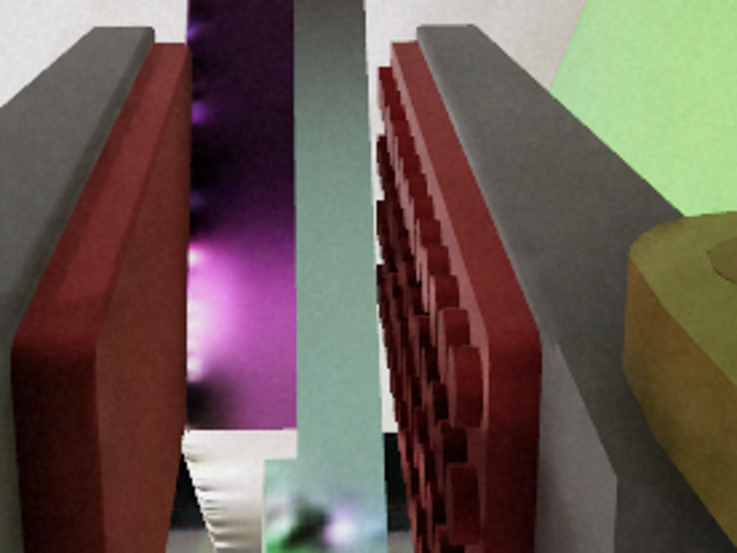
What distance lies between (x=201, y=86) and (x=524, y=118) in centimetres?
3.0

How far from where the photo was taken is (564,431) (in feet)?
0.157

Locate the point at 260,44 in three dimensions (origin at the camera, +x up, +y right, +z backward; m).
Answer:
(0.017, -0.008, -0.101)

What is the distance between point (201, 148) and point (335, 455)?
0.023 m

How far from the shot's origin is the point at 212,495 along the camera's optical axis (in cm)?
11.1

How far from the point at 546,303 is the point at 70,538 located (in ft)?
0.065

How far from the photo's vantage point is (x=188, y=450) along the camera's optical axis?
0.096 m

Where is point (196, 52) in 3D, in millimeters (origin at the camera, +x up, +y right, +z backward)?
(16, -12, -100)

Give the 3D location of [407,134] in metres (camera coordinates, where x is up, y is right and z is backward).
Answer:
(0.009, 0.002, -0.087)

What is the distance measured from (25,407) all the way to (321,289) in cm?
5.3

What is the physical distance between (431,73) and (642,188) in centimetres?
3.0

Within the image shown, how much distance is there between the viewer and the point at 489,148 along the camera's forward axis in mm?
72

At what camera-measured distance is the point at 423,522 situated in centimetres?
7.4

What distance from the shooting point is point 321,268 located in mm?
105

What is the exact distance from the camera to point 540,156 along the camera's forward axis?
0.071 meters

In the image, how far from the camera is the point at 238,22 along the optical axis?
0.101 m

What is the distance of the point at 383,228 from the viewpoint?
0.332ft
